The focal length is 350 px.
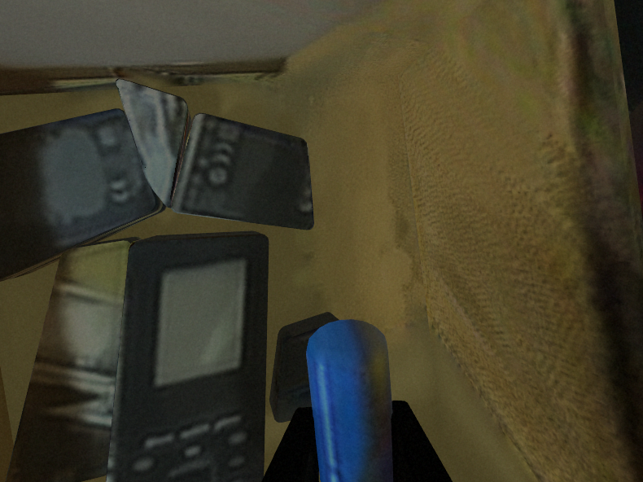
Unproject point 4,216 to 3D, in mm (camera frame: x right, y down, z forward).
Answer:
(-104, -9, 115)

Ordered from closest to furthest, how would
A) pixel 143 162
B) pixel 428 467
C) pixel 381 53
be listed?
pixel 428 467 < pixel 143 162 < pixel 381 53

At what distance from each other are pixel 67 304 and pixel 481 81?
0.17m

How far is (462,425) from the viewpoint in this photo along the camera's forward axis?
0.576 feet

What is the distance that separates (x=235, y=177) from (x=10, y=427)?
0.13 meters

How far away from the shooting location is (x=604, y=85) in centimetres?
8.3

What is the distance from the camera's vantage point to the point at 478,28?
0.12 metres

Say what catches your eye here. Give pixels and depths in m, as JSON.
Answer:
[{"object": "phone", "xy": [92, 190], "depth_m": 0.121}]

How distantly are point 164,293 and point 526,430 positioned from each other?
13.8 centimetres

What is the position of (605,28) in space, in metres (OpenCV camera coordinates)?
(0.070, -0.053, 0.079)

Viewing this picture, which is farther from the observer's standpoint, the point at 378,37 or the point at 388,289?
the point at 388,289

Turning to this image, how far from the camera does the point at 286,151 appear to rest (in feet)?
0.42

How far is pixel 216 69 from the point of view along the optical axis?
0.14m

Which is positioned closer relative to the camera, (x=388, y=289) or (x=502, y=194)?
(x=502, y=194)

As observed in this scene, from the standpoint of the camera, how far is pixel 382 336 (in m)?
0.09

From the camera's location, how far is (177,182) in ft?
0.39

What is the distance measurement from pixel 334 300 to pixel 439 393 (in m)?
0.08

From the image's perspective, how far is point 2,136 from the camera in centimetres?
11.3
